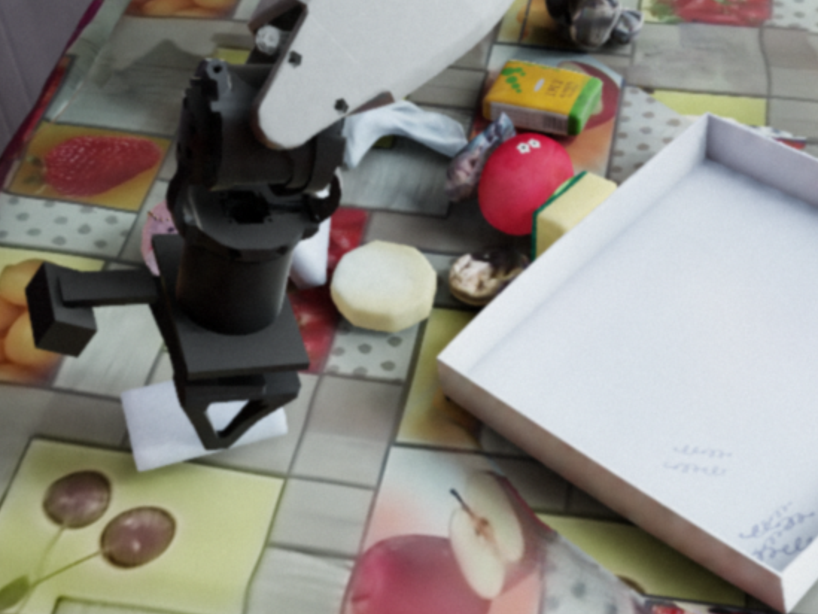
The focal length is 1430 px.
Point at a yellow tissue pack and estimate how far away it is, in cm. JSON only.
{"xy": [577, 99], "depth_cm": 104.7}
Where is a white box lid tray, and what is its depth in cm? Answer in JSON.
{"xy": [715, 358], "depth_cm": 89.6}
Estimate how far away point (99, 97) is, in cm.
109.5
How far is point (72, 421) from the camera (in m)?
0.878
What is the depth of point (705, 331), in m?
0.912
